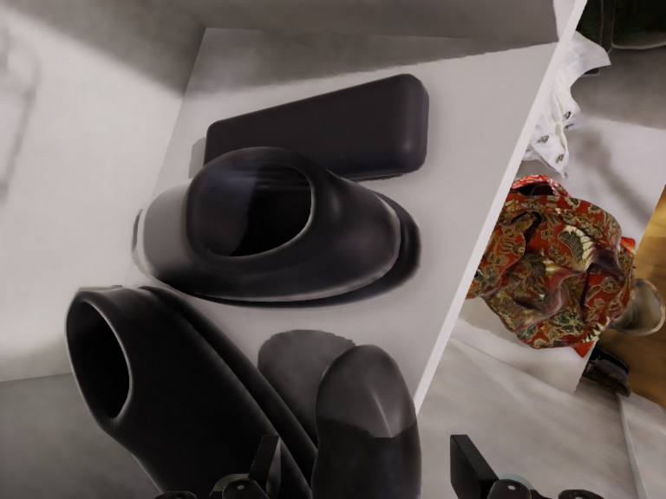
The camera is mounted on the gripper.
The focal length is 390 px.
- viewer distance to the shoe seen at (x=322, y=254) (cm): 17.3
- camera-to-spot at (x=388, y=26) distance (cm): 24.0
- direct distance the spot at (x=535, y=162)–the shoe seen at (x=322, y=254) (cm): 112.5
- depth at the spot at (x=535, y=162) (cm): 110.8
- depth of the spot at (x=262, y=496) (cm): 12.3
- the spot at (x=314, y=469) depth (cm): 18.8
